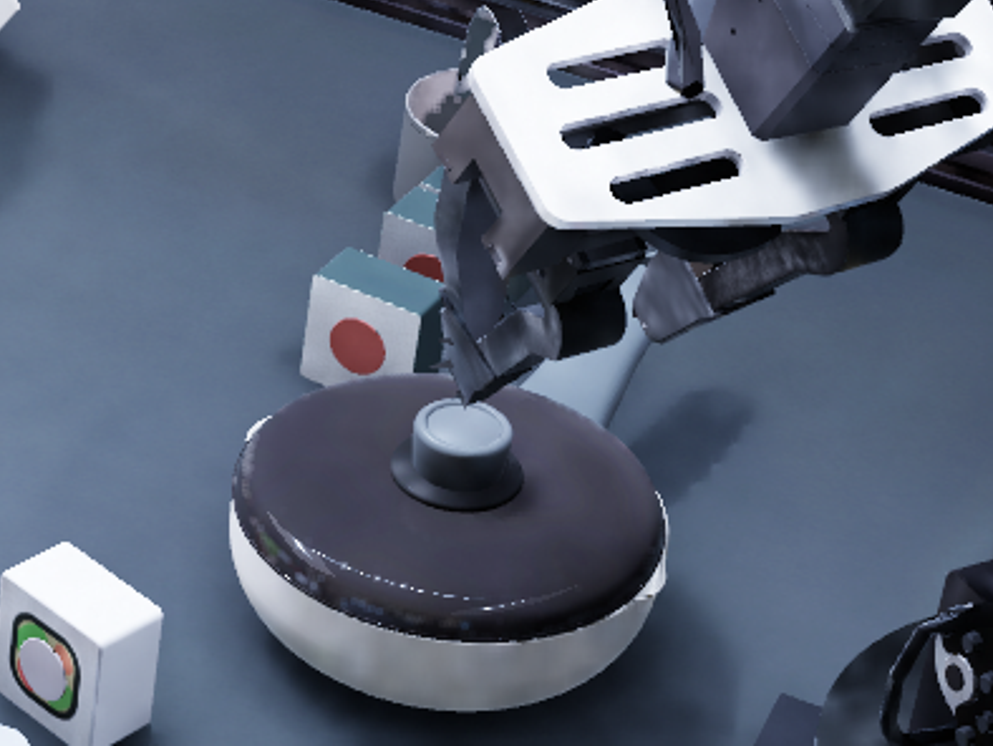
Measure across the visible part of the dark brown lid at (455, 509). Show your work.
Actual span: about 11.3 cm
Edges: (234, 470), (665, 547)
Span in pixels = sqrt((665 - 234)^2 + (547 - 470)^2) = 438 px
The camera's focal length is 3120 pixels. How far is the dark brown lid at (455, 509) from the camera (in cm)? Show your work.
Depth = focal length * actual span / span in pixels = 3120 * 11.3 / 438 = 80.5 cm
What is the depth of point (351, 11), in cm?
113.4
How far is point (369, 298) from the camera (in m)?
0.90
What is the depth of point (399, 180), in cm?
101.4
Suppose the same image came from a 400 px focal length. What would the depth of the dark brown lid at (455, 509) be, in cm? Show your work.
Depth = focal length * actual span / span in pixels = 400 * 11.3 / 438 = 10.3 cm
